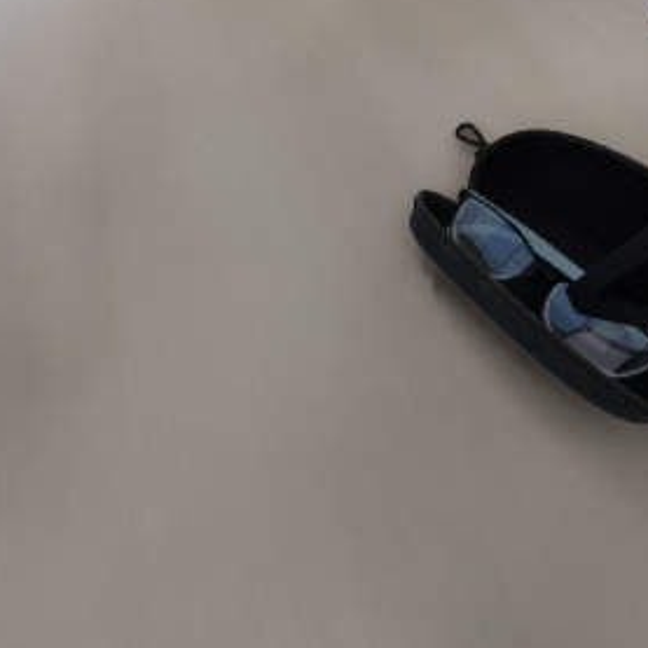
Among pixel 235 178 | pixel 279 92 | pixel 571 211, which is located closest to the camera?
pixel 571 211

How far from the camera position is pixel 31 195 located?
0.409m

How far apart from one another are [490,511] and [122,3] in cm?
62.7

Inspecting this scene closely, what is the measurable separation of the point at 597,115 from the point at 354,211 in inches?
7.24

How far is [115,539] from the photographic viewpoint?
294mm

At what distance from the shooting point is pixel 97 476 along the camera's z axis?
1.012ft

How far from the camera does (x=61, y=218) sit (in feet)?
1.292

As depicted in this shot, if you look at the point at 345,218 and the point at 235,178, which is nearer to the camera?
the point at 345,218

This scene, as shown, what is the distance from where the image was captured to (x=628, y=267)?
249 mm

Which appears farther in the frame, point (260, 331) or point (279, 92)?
point (279, 92)

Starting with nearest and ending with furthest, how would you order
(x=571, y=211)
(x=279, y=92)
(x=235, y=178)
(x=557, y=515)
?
(x=557, y=515) → (x=571, y=211) → (x=235, y=178) → (x=279, y=92)

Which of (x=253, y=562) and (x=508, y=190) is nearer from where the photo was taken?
(x=253, y=562)

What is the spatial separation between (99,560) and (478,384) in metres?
0.240

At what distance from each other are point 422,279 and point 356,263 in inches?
1.72

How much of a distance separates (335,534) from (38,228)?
0.337 metres

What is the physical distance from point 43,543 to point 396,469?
0.702ft

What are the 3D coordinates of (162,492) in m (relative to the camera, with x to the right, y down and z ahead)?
(-0.100, 0.098, 0.302)

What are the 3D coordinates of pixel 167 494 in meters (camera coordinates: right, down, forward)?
(-0.097, 0.099, 0.301)

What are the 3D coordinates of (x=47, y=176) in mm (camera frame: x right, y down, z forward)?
(-265, -141, 416)

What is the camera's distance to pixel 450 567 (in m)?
0.280

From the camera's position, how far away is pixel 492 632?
27.0cm

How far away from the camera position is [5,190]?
0.416 m

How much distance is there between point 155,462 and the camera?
0.309 meters
